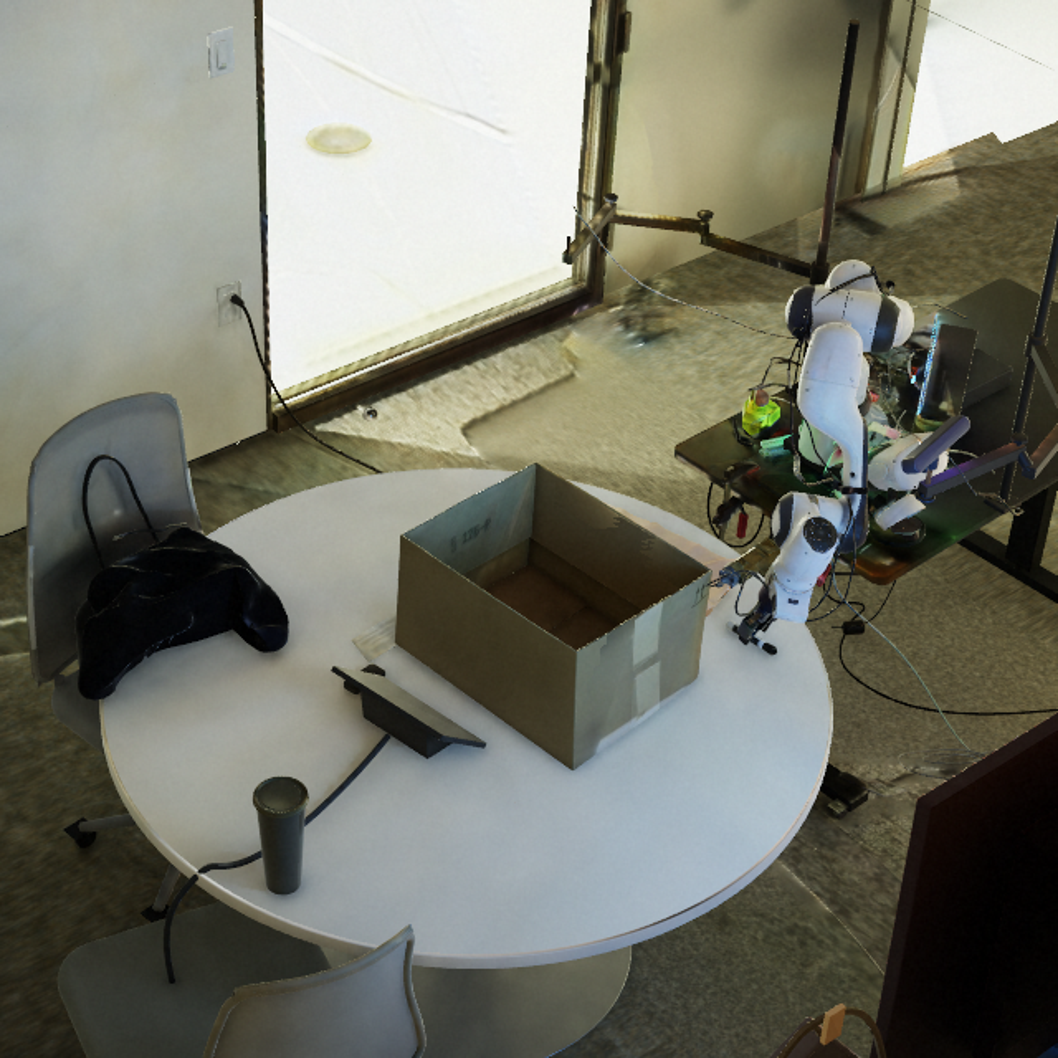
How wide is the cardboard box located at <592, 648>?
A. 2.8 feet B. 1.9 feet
B.
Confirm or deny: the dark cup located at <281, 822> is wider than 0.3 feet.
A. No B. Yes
A.
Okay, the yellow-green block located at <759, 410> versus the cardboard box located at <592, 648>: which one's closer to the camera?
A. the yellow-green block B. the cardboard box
B.
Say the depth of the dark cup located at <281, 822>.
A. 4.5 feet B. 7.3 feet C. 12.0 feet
C.
